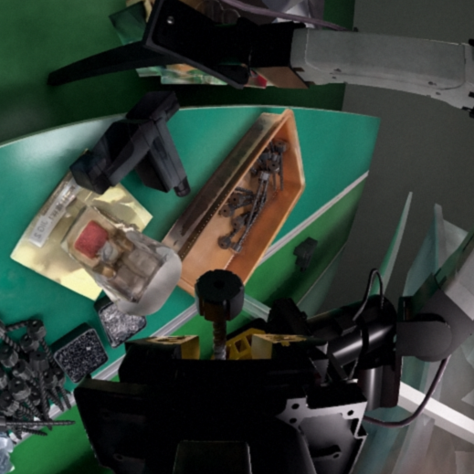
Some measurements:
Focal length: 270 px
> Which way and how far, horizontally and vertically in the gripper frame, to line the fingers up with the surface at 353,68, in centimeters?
right 12.5 cm, up 23.7 cm
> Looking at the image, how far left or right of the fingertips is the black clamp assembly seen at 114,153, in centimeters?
left 11.0 cm
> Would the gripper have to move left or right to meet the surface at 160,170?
left
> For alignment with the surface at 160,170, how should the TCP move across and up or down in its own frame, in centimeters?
left 7.8 cm, up 14.0 cm
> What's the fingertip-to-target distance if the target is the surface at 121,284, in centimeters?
14.3 cm
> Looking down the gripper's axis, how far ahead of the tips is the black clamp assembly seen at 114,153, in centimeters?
9.4 cm
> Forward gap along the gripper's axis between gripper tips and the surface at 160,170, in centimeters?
16.0 cm
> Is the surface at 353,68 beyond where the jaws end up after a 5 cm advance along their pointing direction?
yes
